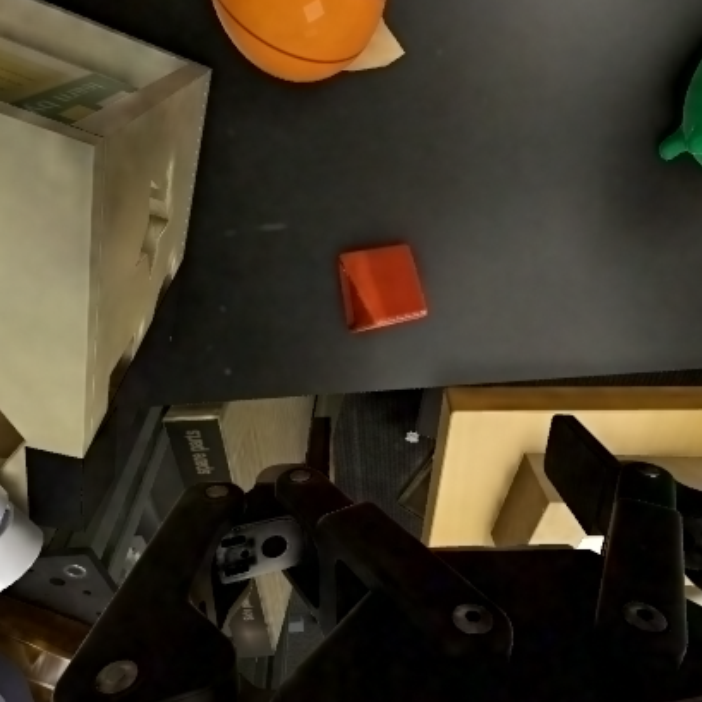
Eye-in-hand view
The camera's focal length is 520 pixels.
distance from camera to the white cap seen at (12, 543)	166 millimeters
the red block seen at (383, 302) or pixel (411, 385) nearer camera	The red block seen at (383, 302)
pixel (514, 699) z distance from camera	64 millimeters
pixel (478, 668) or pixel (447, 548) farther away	Pixel (447, 548)
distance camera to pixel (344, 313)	306 millimeters
